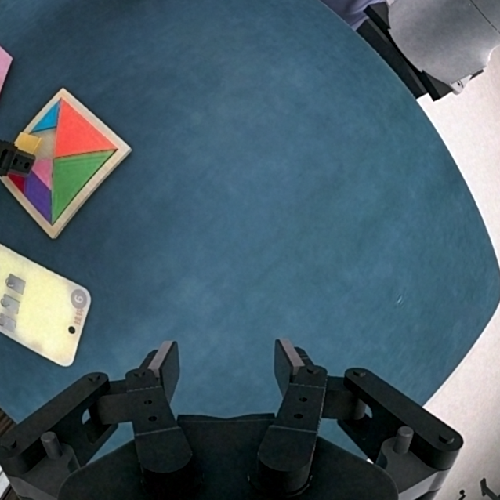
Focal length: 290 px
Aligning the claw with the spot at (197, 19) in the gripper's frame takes 3 centimeters left and 33 centimeters up.
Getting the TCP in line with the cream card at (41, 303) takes 20 centimeters left and 0 centimeters up.
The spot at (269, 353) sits 16 centimeters from the gripper's fingertips.
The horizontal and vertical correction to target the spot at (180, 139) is 5 centimeters left and 16 centimeters up.
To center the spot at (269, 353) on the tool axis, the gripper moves 5 centimeters right and 6 centimeters down.
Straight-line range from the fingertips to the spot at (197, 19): 36 centimeters.
